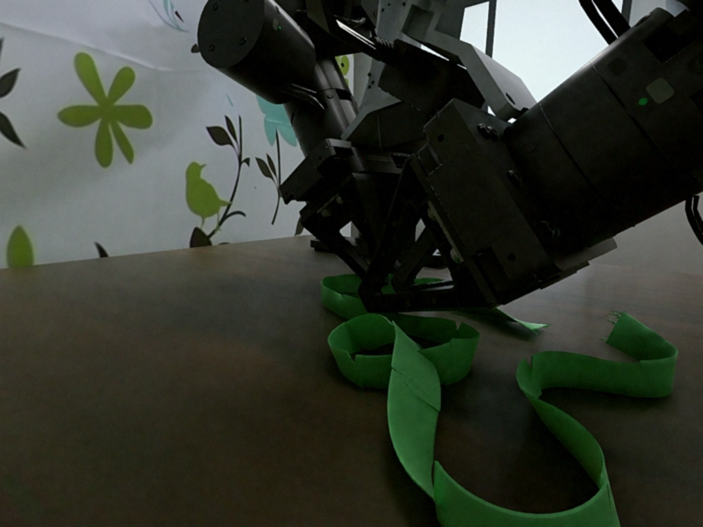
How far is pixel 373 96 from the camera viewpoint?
1.485 feet

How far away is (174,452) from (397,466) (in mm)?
69

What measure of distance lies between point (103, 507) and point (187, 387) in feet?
0.204

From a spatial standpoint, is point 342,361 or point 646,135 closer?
point 646,135

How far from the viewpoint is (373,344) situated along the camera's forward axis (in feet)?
0.655

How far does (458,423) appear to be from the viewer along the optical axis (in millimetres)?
138

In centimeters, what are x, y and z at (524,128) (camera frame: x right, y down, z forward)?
(6.1, -4.7, 13.6)

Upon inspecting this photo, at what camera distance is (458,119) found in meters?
0.123

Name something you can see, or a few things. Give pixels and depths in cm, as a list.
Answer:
- green ribbon [412, 381]: 13.0 cm

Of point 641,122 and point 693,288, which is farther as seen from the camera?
point 693,288

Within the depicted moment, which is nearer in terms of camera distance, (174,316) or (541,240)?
(541,240)

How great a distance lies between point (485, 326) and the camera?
240 millimetres

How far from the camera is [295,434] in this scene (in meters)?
0.130

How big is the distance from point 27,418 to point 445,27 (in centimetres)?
21.7

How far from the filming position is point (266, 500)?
4.03 inches

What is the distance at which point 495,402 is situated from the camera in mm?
153

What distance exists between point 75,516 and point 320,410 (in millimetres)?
76

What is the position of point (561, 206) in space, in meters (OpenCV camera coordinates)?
(0.070, -0.019, 0.129)
